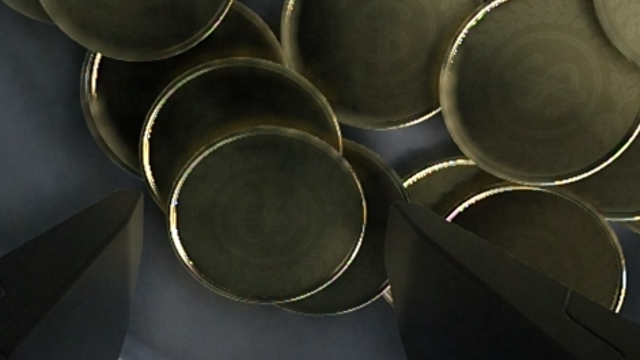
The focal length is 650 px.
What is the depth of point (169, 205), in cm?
10.8
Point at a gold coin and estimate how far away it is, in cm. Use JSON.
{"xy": [238, 232], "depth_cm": 11.1}
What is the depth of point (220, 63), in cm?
10.3
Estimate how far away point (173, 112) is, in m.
0.106
